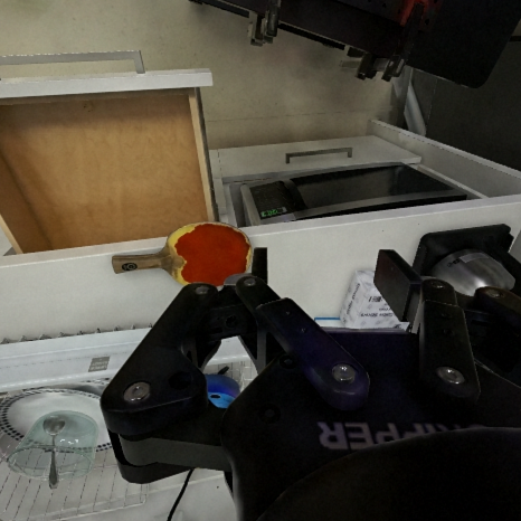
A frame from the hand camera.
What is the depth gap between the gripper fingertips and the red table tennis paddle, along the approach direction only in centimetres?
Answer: 35.5 centimetres.
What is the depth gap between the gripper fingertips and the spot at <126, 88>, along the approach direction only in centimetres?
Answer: 35.6 centimetres.
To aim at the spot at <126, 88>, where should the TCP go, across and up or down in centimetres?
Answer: 24.0 centimetres to the left and 11.7 centimetres up.
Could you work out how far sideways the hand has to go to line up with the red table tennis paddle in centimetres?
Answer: 17.8 centimetres to the left.
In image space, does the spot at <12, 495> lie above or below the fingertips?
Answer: Below.
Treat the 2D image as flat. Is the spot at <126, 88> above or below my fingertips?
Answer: Above.
